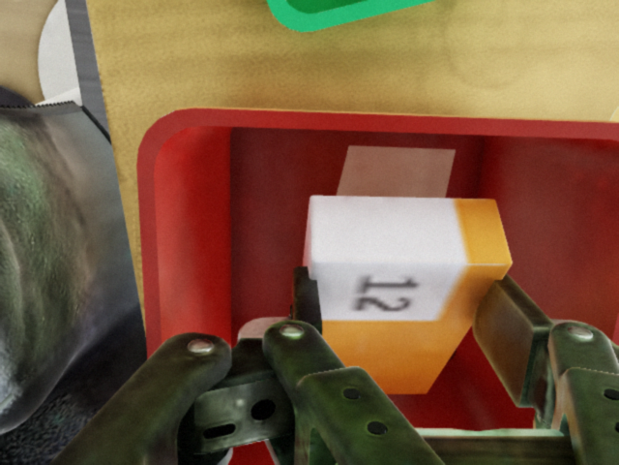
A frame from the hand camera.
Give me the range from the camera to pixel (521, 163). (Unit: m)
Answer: 0.204m.
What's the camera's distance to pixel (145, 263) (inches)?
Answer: 5.7in.
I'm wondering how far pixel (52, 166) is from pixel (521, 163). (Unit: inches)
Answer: 11.5in.
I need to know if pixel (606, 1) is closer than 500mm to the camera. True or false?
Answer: True.
